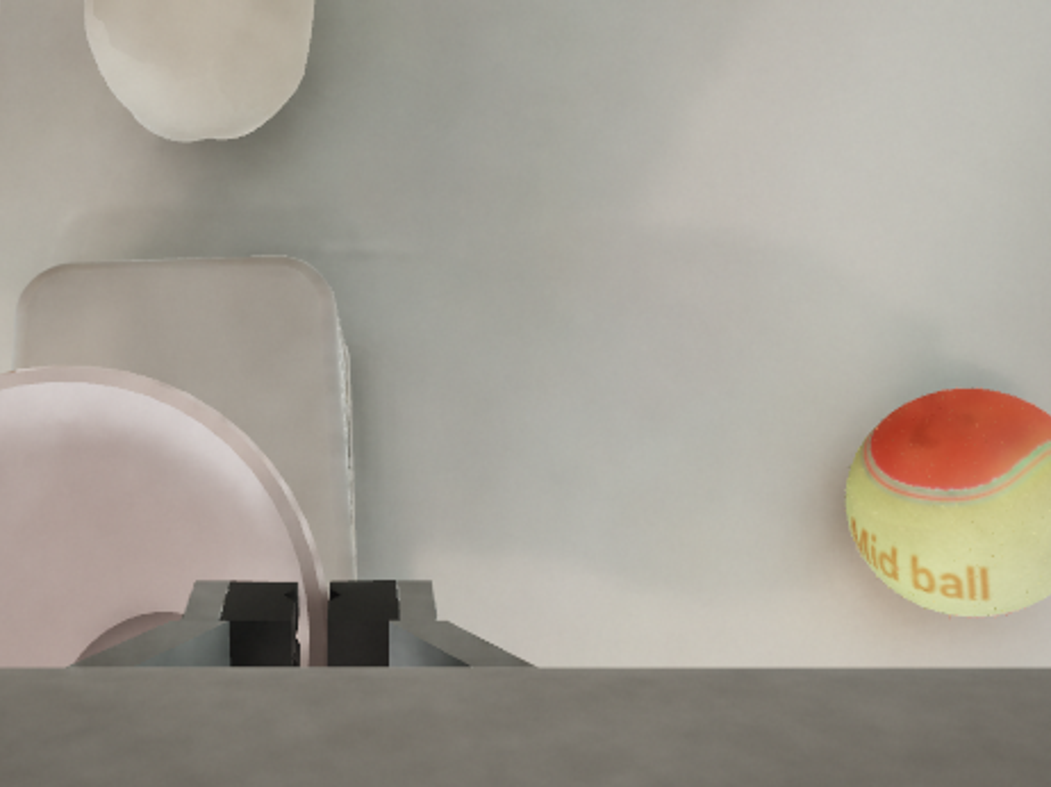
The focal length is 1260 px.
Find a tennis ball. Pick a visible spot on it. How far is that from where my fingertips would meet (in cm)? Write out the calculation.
Where the fingertips would meet: pixel (315, 625), depth ≈ 18.4 cm
Tennis ball: pixel (917, 485), depth ≈ 34.2 cm
Forward = object depth - fingertip depth = 34.2 - 18.4 = 15.8 cm
Right of the fingertips ≈ 15.7 cm
Down from the fingertips ≈ -1.1 cm
Distance = sqrt(forward^2 + right^2 + down^2) = sqrt(15.8^2 + 15.7^2 + (-1.1)^2) = 22.3 cm
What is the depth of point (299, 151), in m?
0.433
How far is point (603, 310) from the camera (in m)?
0.417
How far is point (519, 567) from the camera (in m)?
0.389
